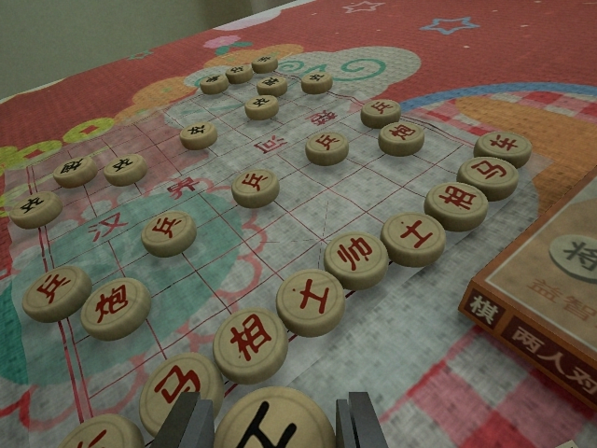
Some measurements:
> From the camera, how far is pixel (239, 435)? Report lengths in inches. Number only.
2.9
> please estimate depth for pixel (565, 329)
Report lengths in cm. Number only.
10.4
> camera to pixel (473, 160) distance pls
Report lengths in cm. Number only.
18.1
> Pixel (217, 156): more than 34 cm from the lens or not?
no
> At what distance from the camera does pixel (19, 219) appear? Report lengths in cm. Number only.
20.5
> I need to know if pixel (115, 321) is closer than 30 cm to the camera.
yes
